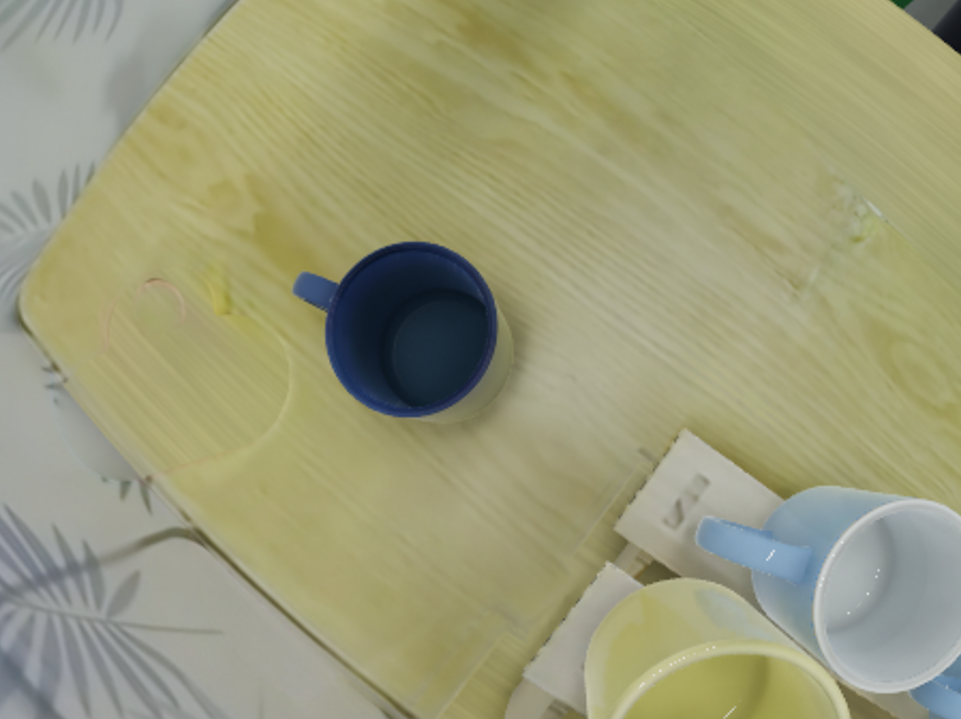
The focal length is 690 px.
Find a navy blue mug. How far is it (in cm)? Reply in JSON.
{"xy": [429, 304], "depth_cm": 39.0}
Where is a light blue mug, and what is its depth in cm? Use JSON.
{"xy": [829, 553], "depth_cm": 23.9}
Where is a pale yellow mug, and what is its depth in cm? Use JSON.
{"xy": [664, 664], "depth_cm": 17.8}
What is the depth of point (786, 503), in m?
0.324
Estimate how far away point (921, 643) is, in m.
0.255
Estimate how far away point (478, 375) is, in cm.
29.6
